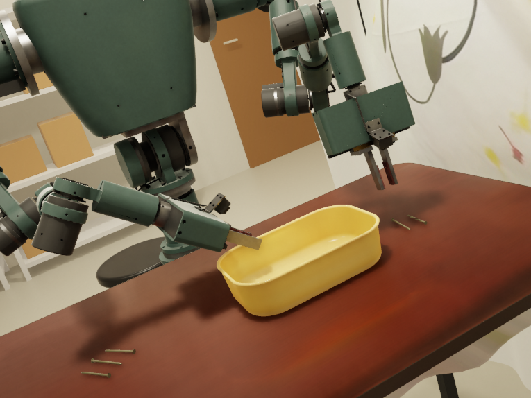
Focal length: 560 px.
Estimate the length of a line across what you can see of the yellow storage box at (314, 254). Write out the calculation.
Physical span ≈ 23.4 cm
Opposite edges: (231, 292), (378, 225)
Span in the image = √((378 − 231)² + (292 − 225)²) = 162 px
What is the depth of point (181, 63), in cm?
117.8
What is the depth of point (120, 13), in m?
1.090
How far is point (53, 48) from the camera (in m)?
1.058
